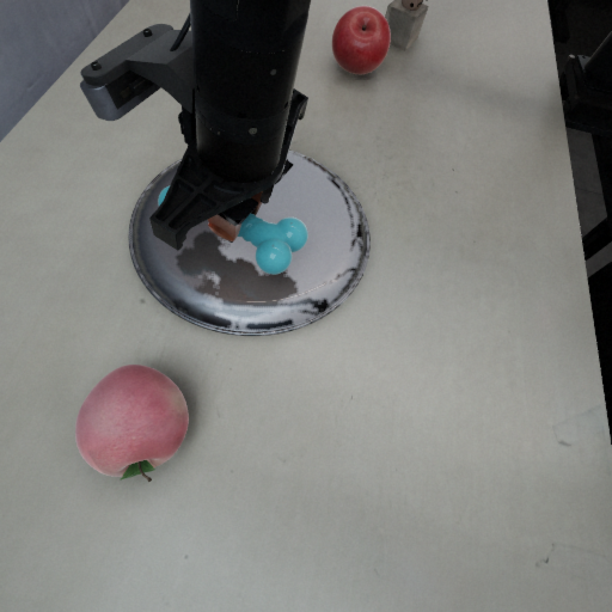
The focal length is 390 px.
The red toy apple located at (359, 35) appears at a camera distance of 52.2 centimeters.
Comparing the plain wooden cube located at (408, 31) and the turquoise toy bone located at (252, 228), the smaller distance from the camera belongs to the turquoise toy bone.
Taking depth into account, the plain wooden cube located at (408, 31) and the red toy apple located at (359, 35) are 13.4 centimeters apart.
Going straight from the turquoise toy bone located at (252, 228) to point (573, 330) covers 35.1 centimeters.
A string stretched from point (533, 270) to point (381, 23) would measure 38.0 centimeters.
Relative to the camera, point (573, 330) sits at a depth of 41.6 centimeters.
